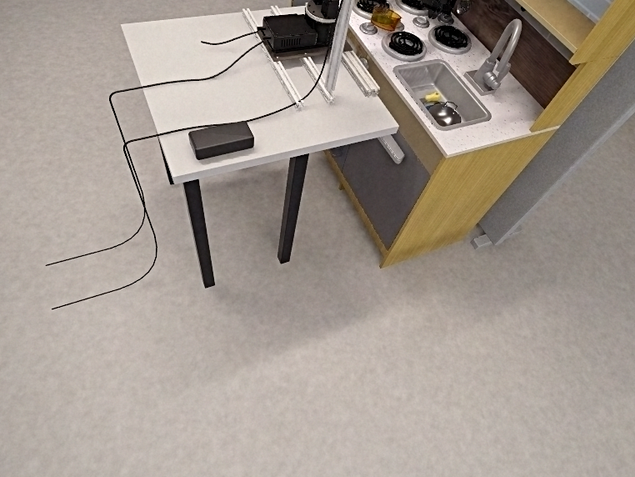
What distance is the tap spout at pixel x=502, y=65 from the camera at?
Close to 0.99 meters.
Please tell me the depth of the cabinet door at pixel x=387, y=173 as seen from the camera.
That's 1.27 meters.
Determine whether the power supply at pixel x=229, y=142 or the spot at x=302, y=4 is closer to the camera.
Should be the power supply at pixel x=229, y=142.
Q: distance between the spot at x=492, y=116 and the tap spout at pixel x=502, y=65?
They're about 0.14 meters apart.
